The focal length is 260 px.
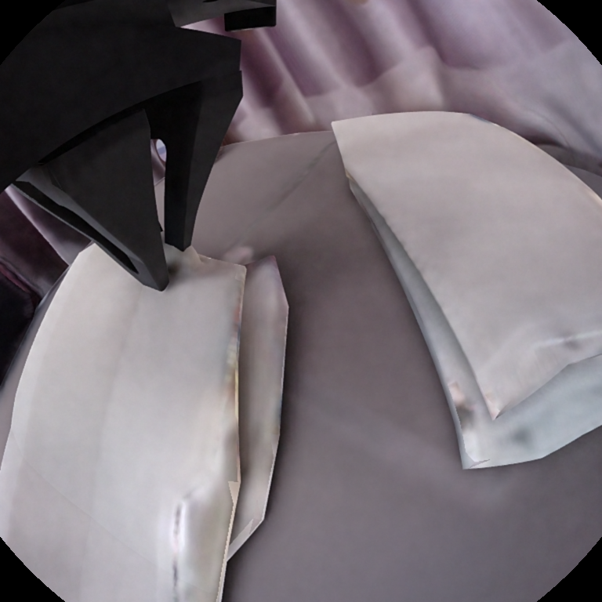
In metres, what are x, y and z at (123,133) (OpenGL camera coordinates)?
(-0.030, 0.028, -0.031)

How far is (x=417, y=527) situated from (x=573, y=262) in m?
0.11

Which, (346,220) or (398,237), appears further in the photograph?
(346,220)

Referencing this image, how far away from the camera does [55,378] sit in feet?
0.26

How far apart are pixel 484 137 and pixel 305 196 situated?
0.14 metres

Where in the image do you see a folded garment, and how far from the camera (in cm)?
[520,300], 6.5 cm

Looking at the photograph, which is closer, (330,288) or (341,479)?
(341,479)

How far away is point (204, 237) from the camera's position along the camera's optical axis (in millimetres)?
172

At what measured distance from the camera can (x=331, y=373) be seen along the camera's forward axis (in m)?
0.09

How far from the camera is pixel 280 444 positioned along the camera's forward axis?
78 mm

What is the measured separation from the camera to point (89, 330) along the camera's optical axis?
0.09 metres

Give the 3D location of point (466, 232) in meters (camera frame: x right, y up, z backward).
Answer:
(0.065, 0.027, -0.087)

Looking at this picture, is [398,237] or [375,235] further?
[375,235]

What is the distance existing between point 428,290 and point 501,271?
0.03 meters

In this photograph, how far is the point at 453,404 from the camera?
66 mm

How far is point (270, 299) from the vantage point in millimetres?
100

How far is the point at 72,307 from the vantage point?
3.83 inches

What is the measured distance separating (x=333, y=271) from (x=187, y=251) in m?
0.06
